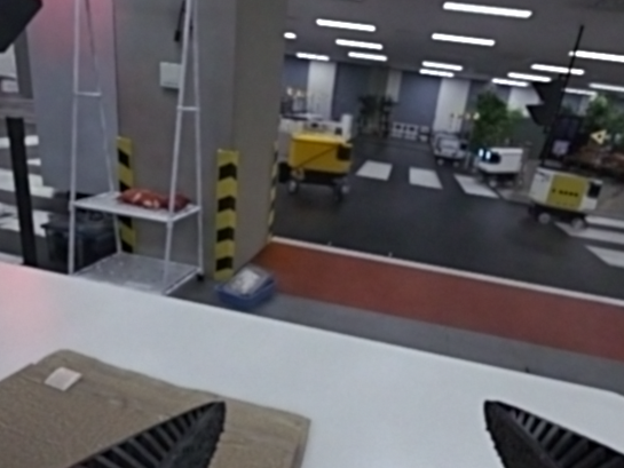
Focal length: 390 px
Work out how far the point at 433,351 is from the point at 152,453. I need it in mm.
2018 mm
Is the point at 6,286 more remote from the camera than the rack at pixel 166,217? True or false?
false
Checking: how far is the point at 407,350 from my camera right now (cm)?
58.1 cm
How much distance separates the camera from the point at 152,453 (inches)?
4.5 in
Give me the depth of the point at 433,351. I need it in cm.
193.8 cm
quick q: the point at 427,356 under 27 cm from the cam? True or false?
false
